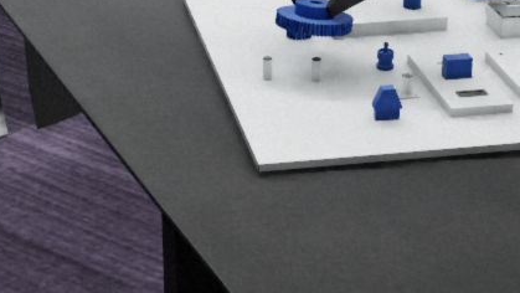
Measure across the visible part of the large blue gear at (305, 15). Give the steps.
Physical size ≈ 6.2 cm
Edge pixels: (277, 11), (352, 22)
Apparent size = sqrt((352 - 277)^2 + (22 - 11)^2) = 76 px
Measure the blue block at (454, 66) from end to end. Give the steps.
Physical size ≈ 2.4 cm
Edge pixels: (442, 66), (472, 66)
Apparent size = 472 - 442 = 30 px
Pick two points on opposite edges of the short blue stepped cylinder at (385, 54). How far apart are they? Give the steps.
Physical size ≈ 2.4 cm
Edge pixels: (385, 42), (385, 70)
Apparent size = 70 - 42 = 28 px
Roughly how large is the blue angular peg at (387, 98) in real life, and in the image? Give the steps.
Physical size ≈ 2.8 cm
Edge pixels: (387, 85), (387, 120)
Apparent size = 120 - 85 = 35 px
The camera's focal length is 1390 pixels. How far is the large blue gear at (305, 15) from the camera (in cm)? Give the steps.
Depth = focal length * physical size / apparent size = 1390 * 6.2 / 76 = 113.4 cm
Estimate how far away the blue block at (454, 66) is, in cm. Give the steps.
Depth = focal length * physical size / apparent size = 1390 * 2.4 / 30 = 111.2 cm
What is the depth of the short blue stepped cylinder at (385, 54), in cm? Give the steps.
Depth = focal length * physical size / apparent size = 1390 * 2.4 / 28 = 119.1 cm
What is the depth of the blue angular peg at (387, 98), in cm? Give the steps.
Depth = focal length * physical size / apparent size = 1390 * 2.8 / 35 = 111.2 cm
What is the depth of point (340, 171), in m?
1.01
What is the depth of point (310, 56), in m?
1.19
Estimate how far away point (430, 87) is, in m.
1.12
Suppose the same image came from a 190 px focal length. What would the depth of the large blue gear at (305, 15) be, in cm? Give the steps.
Depth = focal length * physical size / apparent size = 190 * 6.2 / 76 = 15.5 cm
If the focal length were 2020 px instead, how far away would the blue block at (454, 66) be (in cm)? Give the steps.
Depth = focal length * physical size / apparent size = 2020 * 2.4 / 30 = 161.6 cm
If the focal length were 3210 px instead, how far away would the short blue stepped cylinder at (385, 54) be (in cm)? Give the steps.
Depth = focal length * physical size / apparent size = 3210 * 2.4 / 28 = 275.1 cm
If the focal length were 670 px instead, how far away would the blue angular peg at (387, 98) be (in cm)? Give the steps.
Depth = focal length * physical size / apparent size = 670 * 2.8 / 35 = 53.6 cm
